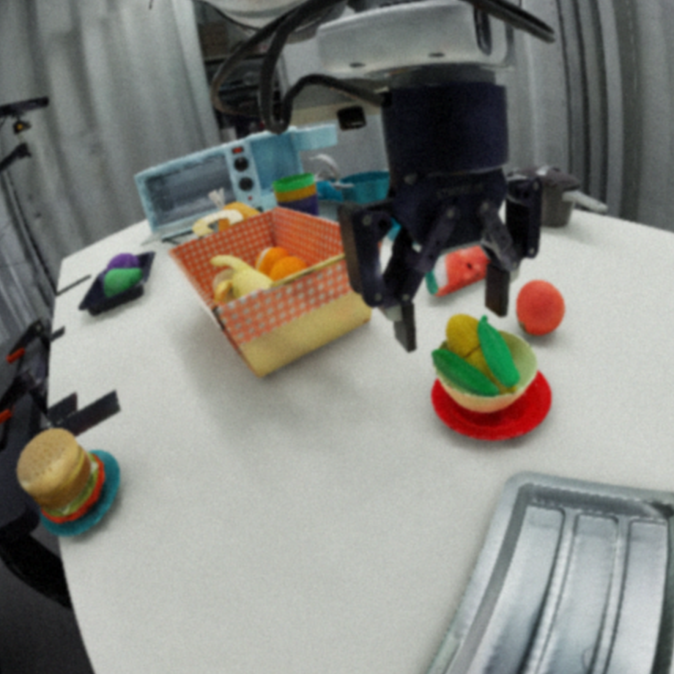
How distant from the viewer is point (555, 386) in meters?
0.283

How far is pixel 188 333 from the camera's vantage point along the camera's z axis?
484mm

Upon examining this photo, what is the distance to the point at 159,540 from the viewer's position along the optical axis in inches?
9.16

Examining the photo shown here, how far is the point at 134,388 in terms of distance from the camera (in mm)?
400

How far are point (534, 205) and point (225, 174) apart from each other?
1015mm

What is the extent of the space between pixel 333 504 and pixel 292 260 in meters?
0.317

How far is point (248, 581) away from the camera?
0.663 ft

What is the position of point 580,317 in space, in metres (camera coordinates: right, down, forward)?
(0.262, -0.018, 0.348)

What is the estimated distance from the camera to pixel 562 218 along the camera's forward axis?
528 millimetres

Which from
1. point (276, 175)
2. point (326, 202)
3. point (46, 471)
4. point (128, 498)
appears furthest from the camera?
point (276, 175)

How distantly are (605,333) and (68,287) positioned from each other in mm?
1130

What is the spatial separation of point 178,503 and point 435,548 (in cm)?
19.3

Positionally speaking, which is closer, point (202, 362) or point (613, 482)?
point (613, 482)

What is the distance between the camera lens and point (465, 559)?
189 mm

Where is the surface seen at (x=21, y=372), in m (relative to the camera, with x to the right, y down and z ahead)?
(-0.417, 0.054, 0.375)

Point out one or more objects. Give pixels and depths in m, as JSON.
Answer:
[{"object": "black tray", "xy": [92, 298], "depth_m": 0.645}, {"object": "red fruit", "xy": [547, 304], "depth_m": 0.311}, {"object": "toy hamburger", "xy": [52, 459], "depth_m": 0.229}]

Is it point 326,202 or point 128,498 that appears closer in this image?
point 128,498

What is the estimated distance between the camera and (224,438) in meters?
0.314
